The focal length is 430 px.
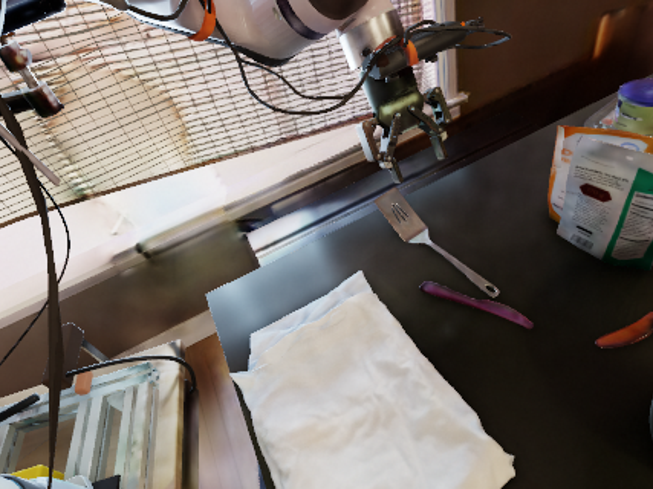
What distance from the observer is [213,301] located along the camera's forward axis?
2.625 ft

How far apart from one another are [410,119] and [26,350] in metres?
1.43

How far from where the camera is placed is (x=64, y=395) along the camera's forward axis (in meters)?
0.70

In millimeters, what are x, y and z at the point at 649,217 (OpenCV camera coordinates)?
(435, -36, 568)

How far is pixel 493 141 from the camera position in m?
1.42

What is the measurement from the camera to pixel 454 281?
0.71 m

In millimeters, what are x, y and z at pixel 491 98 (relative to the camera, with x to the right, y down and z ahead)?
(607, -537, 1569)

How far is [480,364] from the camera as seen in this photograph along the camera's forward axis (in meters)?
0.60

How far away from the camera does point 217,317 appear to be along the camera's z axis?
773 mm

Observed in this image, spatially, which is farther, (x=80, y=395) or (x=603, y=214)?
(x=80, y=395)

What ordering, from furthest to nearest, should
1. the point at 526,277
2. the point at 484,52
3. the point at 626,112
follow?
1. the point at 484,52
2. the point at 626,112
3. the point at 526,277

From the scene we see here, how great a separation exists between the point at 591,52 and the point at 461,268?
144.3cm

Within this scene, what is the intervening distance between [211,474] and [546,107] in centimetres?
181.0

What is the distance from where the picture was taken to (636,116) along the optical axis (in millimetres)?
731

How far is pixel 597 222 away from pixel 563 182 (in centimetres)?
8.7

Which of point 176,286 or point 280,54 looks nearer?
point 280,54

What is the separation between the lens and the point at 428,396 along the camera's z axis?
1.828 feet
